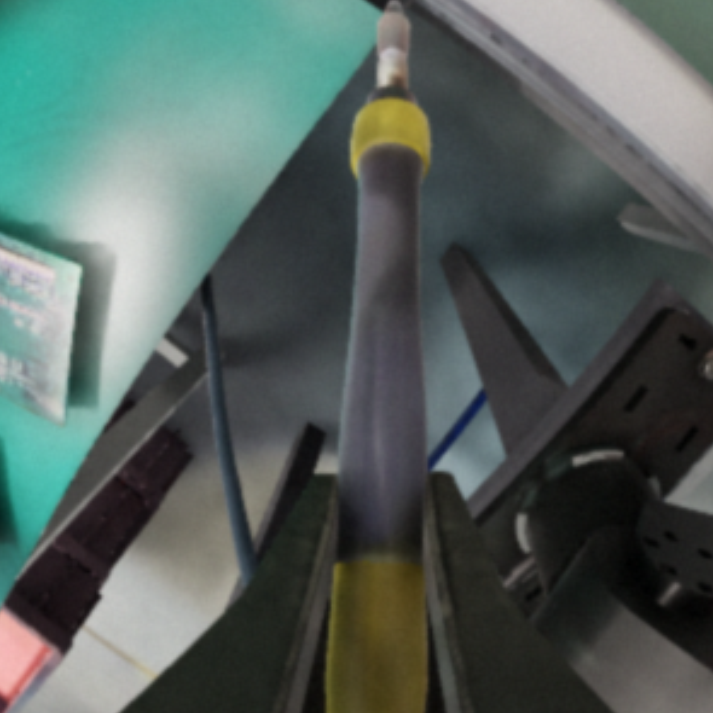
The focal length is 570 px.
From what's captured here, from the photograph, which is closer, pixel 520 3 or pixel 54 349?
pixel 520 3

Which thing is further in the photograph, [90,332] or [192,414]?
[192,414]

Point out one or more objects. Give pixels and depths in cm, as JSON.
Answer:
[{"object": "soldering iron cord", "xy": [238, 506], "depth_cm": 18.9}]

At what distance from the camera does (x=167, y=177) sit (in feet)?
0.769

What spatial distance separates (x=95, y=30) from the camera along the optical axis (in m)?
0.214

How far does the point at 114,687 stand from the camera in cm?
148.9

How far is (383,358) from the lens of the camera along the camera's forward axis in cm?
10.0

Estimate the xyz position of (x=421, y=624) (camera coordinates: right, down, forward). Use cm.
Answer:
(0.9, 4.3, 8.3)

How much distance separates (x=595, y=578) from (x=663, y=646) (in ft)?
0.094

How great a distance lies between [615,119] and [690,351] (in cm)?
11.1

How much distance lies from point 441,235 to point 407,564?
0.922 metres

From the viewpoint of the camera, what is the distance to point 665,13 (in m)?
0.195

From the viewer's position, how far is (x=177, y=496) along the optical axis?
47.07 inches

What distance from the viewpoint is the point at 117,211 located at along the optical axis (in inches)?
9.52

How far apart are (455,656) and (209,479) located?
118.3 cm

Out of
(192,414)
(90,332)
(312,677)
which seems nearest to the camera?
(312,677)

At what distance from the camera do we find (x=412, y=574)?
85 millimetres

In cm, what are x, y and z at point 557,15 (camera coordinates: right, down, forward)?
(8.3, -13.5, 19.0)
